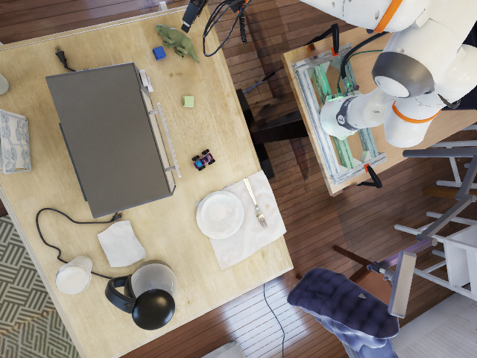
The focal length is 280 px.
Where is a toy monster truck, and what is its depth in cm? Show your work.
Pixel: (202, 159)
Edges: (193, 165), (211, 155)
Apparent span = sqrt((211 - 193)^2 + (165 - 155)^2) = 21 px
Real span ≈ 7.0 cm
Depth = focal length * real span / apparent span = 280 * 7.0 / 21 = 93.3 cm
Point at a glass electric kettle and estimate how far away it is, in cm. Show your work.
Pixel: (154, 306)
Edges: (122, 310), (177, 282)
Apparent span = sqrt((177 - 122)^2 + (310 - 282)^2) = 62 px
Real span ≈ 17.6 cm
Depth = focal length * real span / apparent span = 280 * 17.6 / 62 = 79.5 cm
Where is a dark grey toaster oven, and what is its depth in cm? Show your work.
Pixel: (103, 127)
Edges: (95, 68), (136, 206)
Apparent span = sqrt((136 - 95)^2 + (206 - 68)^2) = 144 px
Real span ≈ 35.6 cm
Depth = focal length * real span / apparent span = 280 * 35.6 / 144 = 69.2 cm
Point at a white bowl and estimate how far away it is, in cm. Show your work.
Pixel: (223, 206)
Edges: (219, 193), (219, 233)
Apparent span = 233 - 193 = 40 px
Real span ≈ 13.7 cm
Depth = focal length * real span / apparent span = 280 * 13.7 / 40 = 95.9 cm
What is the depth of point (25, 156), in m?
0.806
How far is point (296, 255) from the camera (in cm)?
215.7
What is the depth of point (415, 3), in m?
0.432
